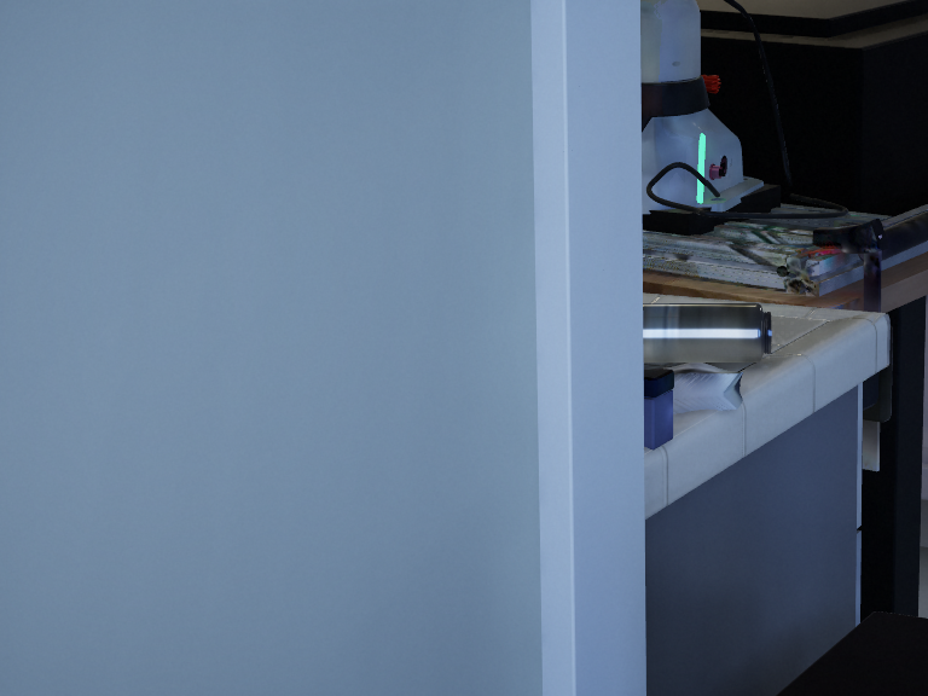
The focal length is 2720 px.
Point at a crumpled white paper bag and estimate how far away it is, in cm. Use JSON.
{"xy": [711, 390], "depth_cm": 215.6}
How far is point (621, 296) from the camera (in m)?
1.88
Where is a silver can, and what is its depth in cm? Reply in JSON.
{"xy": [702, 338], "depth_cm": 230.3}
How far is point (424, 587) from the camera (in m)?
1.71
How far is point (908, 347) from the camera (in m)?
3.46
